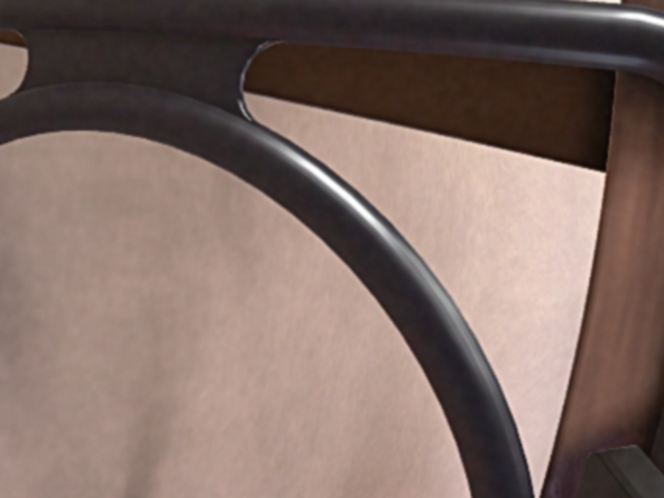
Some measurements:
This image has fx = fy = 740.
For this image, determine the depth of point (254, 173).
About 173 millimeters

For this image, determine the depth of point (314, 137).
About 572 millimeters

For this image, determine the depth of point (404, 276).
About 161 millimeters

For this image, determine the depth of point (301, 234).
About 582 millimeters

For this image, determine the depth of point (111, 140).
About 395 millimeters

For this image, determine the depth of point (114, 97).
About 186 millimeters

